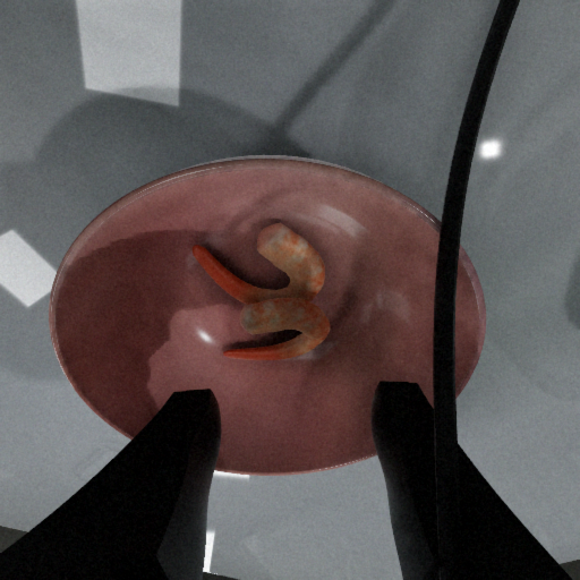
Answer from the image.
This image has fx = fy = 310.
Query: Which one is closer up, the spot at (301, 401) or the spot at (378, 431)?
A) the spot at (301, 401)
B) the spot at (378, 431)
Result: B) the spot at (378, 431)
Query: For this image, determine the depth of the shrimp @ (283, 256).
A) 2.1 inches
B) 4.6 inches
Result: B) 4.6 inches
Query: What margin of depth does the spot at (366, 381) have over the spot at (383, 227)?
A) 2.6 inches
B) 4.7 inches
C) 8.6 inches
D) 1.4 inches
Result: D) 1.4 inches
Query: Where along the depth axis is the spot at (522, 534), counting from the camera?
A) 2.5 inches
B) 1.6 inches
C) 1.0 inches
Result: A) 2.5 inches
